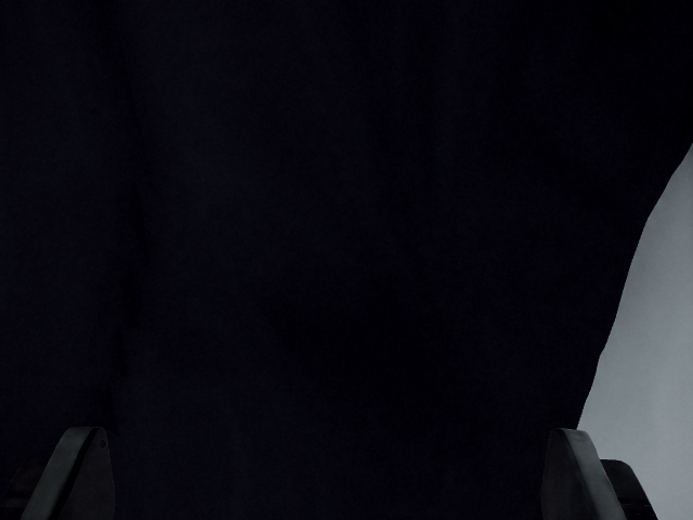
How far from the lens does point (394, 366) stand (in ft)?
0.574

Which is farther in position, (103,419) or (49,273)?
(103,419)

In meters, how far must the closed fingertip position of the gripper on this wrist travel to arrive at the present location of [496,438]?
0.040

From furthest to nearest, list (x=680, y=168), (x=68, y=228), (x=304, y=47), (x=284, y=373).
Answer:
(x=680, y=168) > (x=284, y=373) > (x=68, y=228) > (x=304, y=47)

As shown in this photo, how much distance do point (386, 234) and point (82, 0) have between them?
75mm

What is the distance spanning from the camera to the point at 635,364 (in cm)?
27.3

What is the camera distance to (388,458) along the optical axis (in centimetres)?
20.3

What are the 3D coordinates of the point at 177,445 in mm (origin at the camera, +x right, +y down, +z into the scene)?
(-42, 46, 207)

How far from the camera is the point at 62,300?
184 millimetres

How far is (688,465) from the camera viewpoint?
0.952 feet

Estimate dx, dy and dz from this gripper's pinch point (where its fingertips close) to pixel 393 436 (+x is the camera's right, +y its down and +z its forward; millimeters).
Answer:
(15, 7, 22)

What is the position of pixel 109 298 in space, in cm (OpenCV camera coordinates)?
(-5.4, 0.9, 18.9)

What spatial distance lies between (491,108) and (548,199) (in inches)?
0.95

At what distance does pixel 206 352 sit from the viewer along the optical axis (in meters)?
0.199

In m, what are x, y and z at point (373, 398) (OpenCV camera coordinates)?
(0.006, 0.032, 0.191)

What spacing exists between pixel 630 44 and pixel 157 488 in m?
0.156

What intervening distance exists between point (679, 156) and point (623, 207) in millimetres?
29

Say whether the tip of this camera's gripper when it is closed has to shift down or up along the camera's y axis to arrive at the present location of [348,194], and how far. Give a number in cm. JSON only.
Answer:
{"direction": "up", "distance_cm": 4.7}

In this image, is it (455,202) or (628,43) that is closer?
(455,202)

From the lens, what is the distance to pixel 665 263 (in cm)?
25.7

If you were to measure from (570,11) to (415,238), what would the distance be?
62 mm

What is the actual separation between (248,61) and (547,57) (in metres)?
0.062

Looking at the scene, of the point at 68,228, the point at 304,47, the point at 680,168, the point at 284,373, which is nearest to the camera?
the point at 304,47

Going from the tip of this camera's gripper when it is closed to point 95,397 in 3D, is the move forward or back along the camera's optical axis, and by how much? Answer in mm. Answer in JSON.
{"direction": "forward", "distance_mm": 23}

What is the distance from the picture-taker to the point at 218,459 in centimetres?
21.1

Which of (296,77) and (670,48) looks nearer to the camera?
(296,77)

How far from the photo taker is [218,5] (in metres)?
0.160
